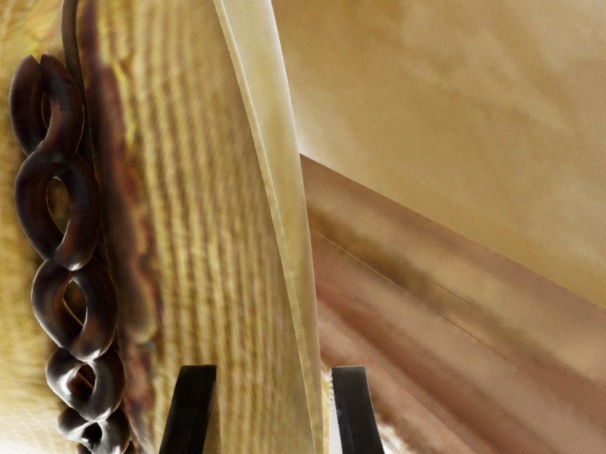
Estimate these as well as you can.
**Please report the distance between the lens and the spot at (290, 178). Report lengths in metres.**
Roughly 0.116 m.

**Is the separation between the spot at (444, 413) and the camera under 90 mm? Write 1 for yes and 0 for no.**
0

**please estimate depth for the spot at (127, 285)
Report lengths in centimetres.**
About 17.3 cm.

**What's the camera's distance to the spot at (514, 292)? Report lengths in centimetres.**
Looks like 17.9 cm.

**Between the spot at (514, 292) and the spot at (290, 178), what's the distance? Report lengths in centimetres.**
~8.3 cm

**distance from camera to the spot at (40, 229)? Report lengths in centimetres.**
The spot at (40, 229) sits about 16.4 cm away.

